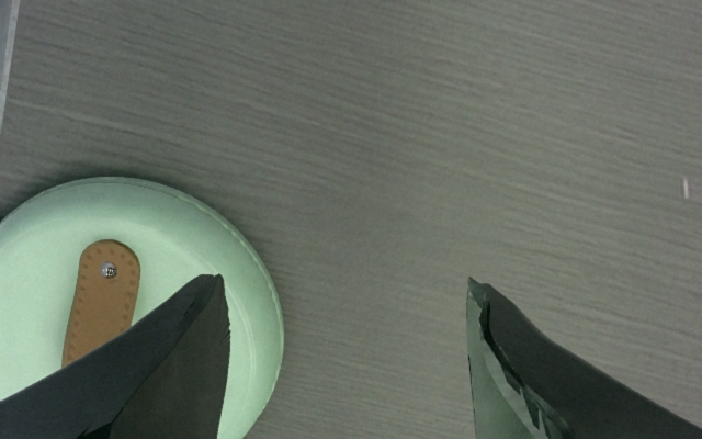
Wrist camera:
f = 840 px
Operator: What depth does the camera see the surface at (168, 353) at?
Robot: The range from the camera to the surface at (168, 353) is 10.3 centimeters.
Operator: Give me the range from the camera to the surface at (405, 389).
Robot: The range from the camera to the surface at (405, 389) is 29.8 centimeters.
Operator: The surface at (113, 162): less than 40 centimeters from camera? Reply YES or NO.
Robot: YES.
Operator: Find the distance between the surface at (14, 269) and the camera.
Robot: Relative to the camera, the surface at (14, 269) sits at a depth of 26.8 centimeters.
Operator: distance from camera to the surface at (416, 128)?
Robot: The surface at (416, 128) lies at roughly 27.0 centimeters from the camera.
Operator: From this vantage point, how far off is the surface at (101, 86)?
Robot: The z-distance from the camera to the surface at (101, 86) is 27.0 centimeters.
Operator: Please tell me the depth of the surface at (350, 166) as seen from the camera.
Robot: The z-distance from the camera to the surface at (350, 166) is 27.4 centimeters.
